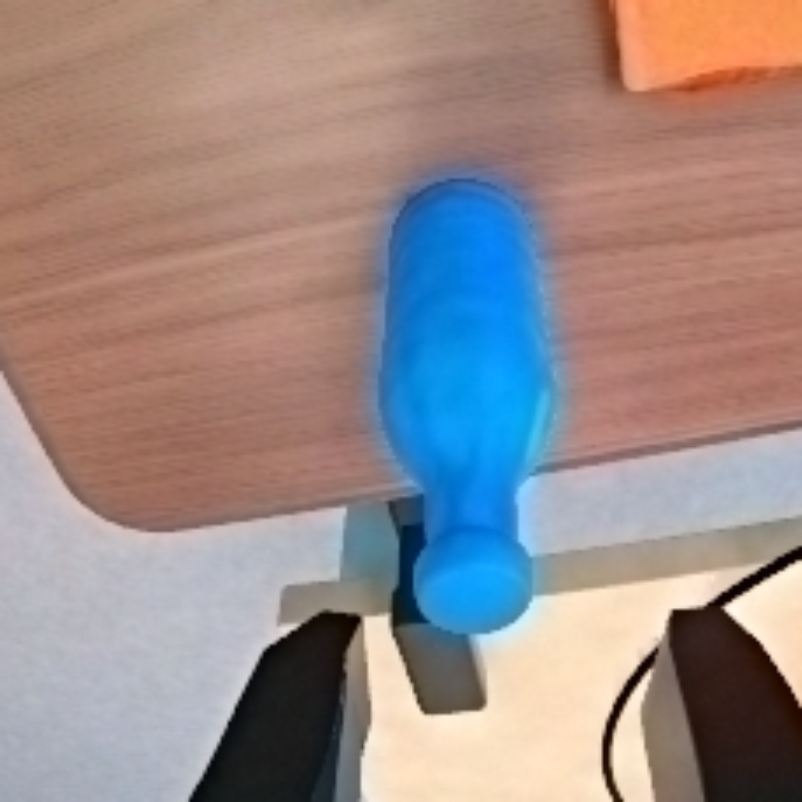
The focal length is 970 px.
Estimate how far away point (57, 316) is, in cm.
23.2
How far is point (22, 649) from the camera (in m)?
1.47
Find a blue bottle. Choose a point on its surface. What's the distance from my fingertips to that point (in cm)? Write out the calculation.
Where the fingertips would meet: at (507, 658), depth ~ 13.1 cm
Blue bottle: at (457, 278), depth ~ 17.6 cm
Forward = object depth - fingertip depth = 17.6 - 13.1 = 4.5 cm
Right of the fingertips ~ -0.7 cm
Down from the fingertips ~ -5.8 cm
Straight-line distance = sqrt(forward**2 + right**2 + down**2) = sqrt(4.5**2 + (-0.7)**2 + (-5.8)**2) = 7.4 cm
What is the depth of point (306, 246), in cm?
22.2
